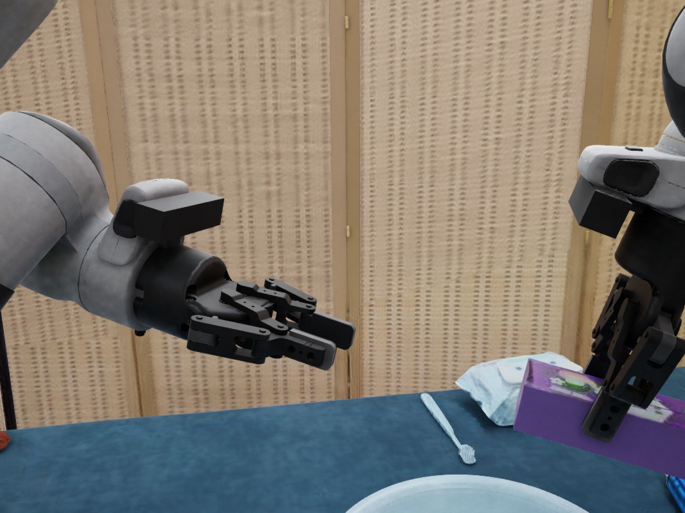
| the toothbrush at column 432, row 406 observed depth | 0.91 metres. |
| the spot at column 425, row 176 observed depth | 1.36 metres. |
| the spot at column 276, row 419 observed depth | 0.90 metres. |
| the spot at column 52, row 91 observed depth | 1.37 metres. |
